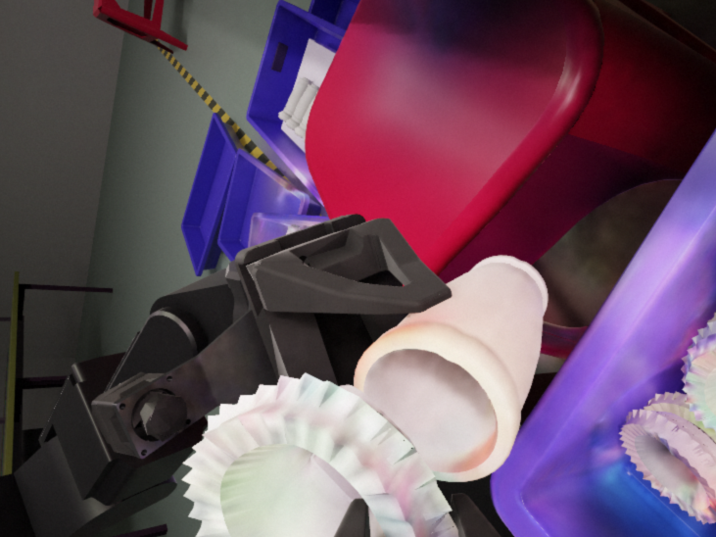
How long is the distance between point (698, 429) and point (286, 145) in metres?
1.264

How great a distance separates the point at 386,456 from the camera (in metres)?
0.087

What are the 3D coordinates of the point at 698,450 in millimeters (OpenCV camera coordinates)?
(170, 91, 225)

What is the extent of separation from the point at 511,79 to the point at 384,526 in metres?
0.371

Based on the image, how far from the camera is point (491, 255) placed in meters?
0.444

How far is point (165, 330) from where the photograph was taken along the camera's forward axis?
309mm

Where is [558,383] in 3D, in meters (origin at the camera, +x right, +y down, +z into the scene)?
(0.111, 0.064, 0.255)

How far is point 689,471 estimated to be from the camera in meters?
0.256

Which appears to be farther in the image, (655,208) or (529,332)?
(655,208)

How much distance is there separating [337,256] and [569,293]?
713 millimetres

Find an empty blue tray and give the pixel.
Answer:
[234,152]

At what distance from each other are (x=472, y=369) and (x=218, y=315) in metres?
0.211

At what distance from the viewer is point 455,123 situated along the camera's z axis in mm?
427

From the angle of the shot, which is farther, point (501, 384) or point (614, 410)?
point (614, 410)

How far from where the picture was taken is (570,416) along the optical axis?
0.247 meters

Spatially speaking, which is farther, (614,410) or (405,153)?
(405,153)

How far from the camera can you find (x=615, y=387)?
25.0 cm

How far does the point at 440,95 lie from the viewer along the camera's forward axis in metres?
0.445
